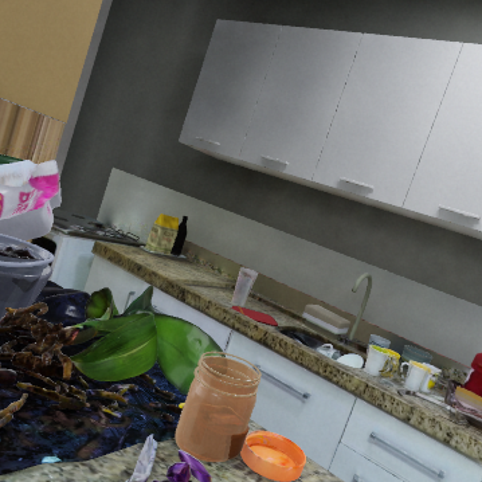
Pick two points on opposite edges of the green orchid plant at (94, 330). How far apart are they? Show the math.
Actual span ≈ 26.9 cm
Edges: (0, 319), (220, 346)
Apparent span = √((220 − 0)² + (346 − 319)²) = 222 px
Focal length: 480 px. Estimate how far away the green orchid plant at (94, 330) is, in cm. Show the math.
Distance from the camera = focal length × actual span ÷ apparent span = 480 × 26.9 ÷ 222 = 58.2 cm
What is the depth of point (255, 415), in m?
1.95
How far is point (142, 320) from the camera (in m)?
0.64
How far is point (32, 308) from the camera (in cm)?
57.0
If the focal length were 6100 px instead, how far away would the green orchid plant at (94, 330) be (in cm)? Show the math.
Distance from the camera = focal length × actual span ÷ apparent span = 6100 × 26.9 ÷ 222 = 739.1 cm
